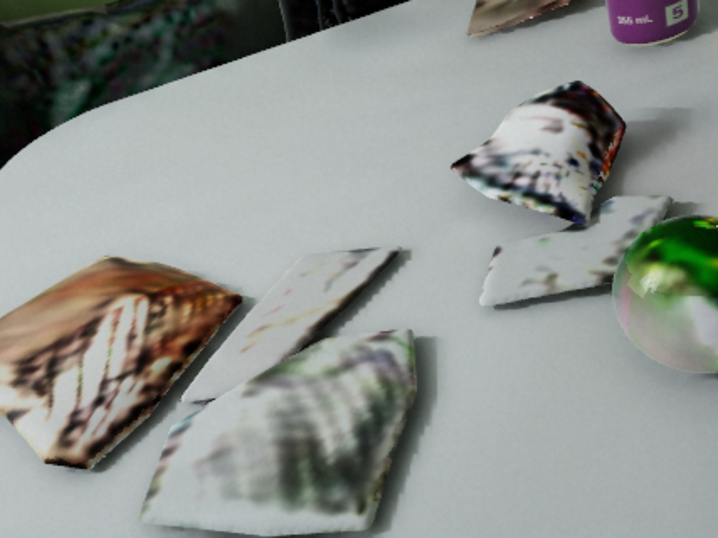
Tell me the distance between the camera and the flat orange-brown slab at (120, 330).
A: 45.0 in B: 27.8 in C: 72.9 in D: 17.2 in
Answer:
D
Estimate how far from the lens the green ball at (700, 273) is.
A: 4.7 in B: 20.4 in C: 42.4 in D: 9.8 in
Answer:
D
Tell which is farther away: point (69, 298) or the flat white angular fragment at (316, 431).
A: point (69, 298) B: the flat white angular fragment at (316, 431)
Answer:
A
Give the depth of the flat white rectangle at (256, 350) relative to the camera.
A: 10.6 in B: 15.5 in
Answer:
B
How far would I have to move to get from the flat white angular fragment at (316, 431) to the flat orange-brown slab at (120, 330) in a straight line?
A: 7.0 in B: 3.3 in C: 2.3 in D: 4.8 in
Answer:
A
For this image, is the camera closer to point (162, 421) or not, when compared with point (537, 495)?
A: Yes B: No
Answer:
B
